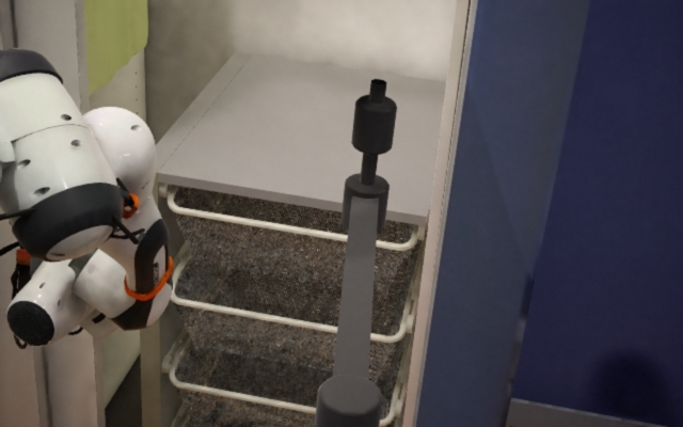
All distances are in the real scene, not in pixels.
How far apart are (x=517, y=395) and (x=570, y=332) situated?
0.23m

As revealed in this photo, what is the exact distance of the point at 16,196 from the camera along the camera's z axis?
0.97m

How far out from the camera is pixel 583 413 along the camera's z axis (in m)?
2.51

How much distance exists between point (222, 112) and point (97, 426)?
642 millimetres

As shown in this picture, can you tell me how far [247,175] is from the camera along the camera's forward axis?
174.9 cm

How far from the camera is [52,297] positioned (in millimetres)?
1345

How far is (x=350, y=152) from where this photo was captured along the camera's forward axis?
1857mm

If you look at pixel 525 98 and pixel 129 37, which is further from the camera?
pixel 129 37

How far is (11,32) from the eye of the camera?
158.5cm

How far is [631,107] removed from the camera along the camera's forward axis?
213.2cm

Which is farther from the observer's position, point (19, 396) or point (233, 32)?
point (233, 32)

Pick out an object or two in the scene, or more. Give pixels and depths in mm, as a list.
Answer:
- basket (187, 211): 1755 mm

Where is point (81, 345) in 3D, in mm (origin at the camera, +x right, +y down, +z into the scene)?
(-472, 239, 1876)

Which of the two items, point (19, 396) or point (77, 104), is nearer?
point (77, 104)

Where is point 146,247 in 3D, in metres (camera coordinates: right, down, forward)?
(-0.229, 0.039, 1.213)

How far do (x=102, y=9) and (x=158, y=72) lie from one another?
1.401ft

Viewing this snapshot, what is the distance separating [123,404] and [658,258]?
1.27m

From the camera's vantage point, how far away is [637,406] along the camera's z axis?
247.7cm
